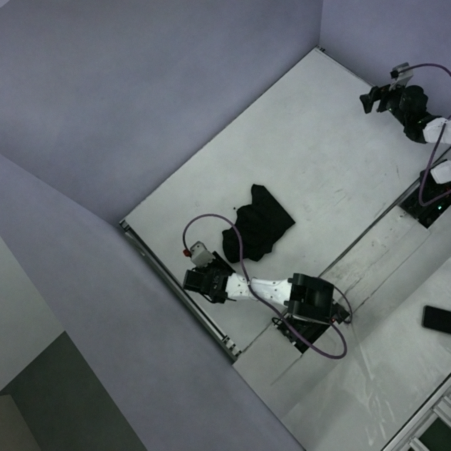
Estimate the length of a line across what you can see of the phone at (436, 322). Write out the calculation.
Physical size ~ 7.5 cm
Edge pixels: (434, 331), (440, 308)
Apparent size = sqrt((440 - 434)**2 + (331 - 308)**2) = 24 px
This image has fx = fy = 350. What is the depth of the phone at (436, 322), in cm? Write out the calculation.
Distance = focal length * physical size / apparent size = 350 * 7.5 / 24 = 109.4 cm
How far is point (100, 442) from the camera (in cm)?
187.4
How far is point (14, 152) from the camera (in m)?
0.898
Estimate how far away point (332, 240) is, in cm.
124.9
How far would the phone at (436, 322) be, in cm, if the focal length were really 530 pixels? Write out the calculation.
Distance = focal length * physical size / apparent size = 530 * 7.5 / 24 = 165.6 cm
